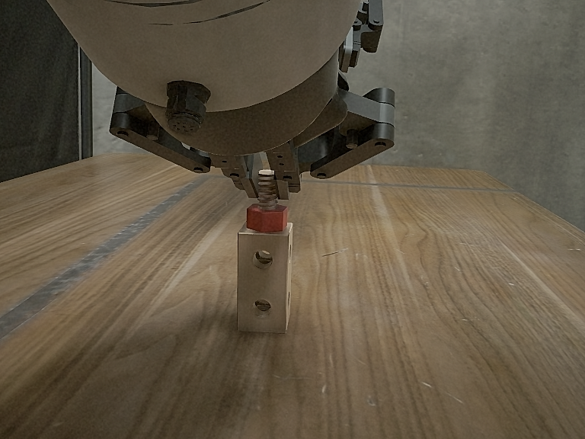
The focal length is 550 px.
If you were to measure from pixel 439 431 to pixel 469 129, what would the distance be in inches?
34.87

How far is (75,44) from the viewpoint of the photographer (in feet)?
3.380

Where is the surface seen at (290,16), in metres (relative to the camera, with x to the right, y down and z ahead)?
(0.000, -0.045, 0.122)

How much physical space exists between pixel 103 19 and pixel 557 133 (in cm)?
105.9

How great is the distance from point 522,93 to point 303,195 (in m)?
0.530

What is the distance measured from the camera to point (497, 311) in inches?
14.78

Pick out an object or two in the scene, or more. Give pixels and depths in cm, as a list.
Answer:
- red screw (268, 221): 31.4 cm
- wooden block (256, 285): 32.1 cm

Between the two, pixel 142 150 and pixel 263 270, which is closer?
pixel 263 270

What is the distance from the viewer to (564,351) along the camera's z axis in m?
0.320

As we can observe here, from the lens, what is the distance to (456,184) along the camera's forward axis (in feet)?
2.907

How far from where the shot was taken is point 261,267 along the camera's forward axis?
1.054ft

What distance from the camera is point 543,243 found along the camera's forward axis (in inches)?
21.70

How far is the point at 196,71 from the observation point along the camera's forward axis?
5.13 inches

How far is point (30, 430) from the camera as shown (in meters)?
0.230

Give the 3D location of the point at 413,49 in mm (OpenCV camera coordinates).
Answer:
(227, -318, 1021)

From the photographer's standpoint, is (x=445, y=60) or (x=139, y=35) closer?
(x=139, y=35)

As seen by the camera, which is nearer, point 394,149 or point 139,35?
point 139,35

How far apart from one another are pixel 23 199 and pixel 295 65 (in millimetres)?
612
